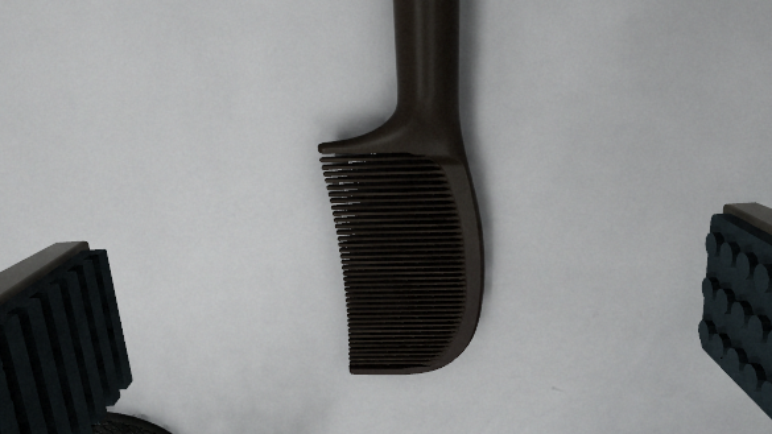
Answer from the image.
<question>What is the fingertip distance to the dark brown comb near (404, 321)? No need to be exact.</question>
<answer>About 0.15 m from the dark brown comb near (404, 321).</answer>
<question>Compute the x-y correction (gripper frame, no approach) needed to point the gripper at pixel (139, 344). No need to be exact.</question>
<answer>Aligning the claw with pixel (139, 344) in gripper coordinates takes 0.10 m to the left and 0.08 m down.</answer>
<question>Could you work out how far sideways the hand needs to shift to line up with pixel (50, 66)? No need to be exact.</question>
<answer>About 0.11 m to the left.</answer>
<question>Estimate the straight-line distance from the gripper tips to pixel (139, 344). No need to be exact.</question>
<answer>Around 0.20 m to pixel (139, 344).</answer>
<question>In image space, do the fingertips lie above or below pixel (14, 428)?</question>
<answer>The fingertips appear above pixel (14, 428) in the frame.</answer>
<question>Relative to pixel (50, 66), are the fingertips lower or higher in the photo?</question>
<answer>In the photo, the fingertips appear lower than pixel (50, 66).</answer>
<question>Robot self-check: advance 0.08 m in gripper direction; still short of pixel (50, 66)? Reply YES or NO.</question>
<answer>YES</answer>
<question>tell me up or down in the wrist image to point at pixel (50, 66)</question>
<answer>Up.</answer>
